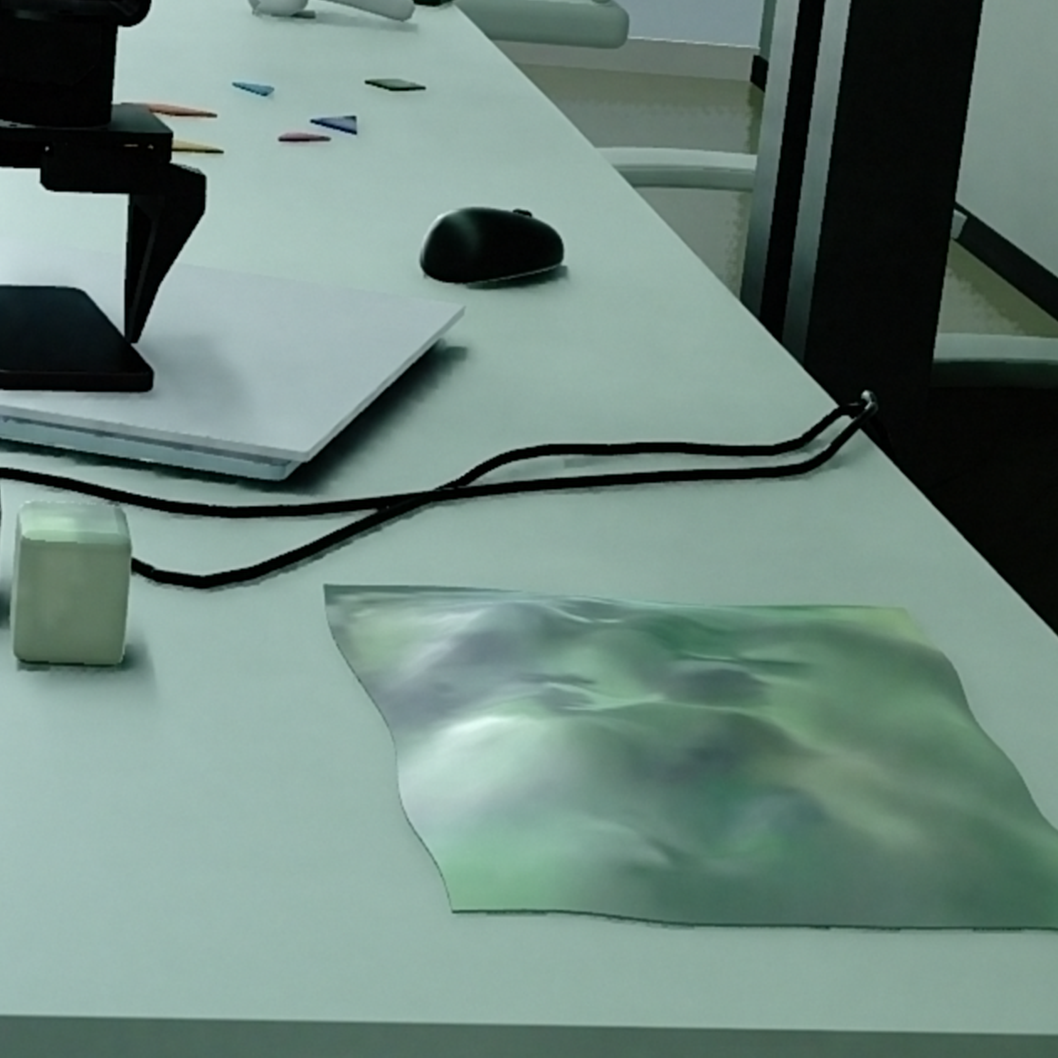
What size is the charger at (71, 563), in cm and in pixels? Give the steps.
Physical size ≈ 6.0 cm
Edge pixels: (65, 665), (76, 503)
Size in pixels = √((76 − 65)² + (665 − 503)²) = 162 px
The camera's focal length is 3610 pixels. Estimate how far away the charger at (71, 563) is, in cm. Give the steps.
Depth = focal length × physical size ÷ size in pixels = 3610 × 6.0 ÷ 162 = 133.7 cm
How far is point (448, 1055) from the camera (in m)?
1.007
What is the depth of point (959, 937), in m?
1.103
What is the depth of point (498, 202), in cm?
214.5
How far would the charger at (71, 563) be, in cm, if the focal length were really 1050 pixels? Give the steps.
Depth = focal length × physical size ÷ size in pixels = 1050 × 6.0 ÷ 162 = 38.9 cm
